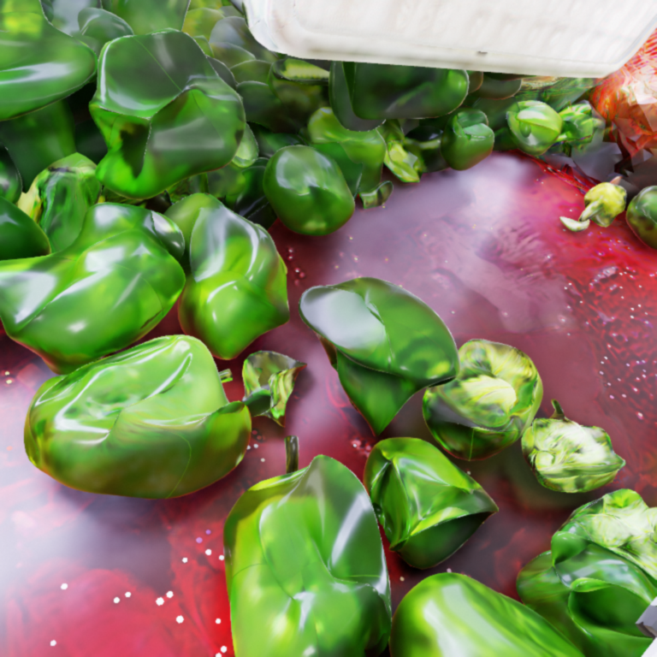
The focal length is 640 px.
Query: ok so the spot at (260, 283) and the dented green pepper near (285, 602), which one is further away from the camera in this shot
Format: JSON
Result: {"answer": "spot at (260, 283)"}
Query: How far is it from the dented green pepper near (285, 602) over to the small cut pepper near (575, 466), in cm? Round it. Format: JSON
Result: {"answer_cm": 25}
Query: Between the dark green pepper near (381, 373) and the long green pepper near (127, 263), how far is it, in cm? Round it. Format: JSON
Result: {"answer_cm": 17}
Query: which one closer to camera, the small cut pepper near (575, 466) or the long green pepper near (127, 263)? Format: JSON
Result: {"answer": "long green pepper"}
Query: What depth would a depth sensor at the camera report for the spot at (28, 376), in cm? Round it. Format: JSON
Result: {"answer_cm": 42}
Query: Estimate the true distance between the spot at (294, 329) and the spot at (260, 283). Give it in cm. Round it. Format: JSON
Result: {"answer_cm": 7}
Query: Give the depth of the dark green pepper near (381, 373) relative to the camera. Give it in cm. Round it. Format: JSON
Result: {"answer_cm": 41}
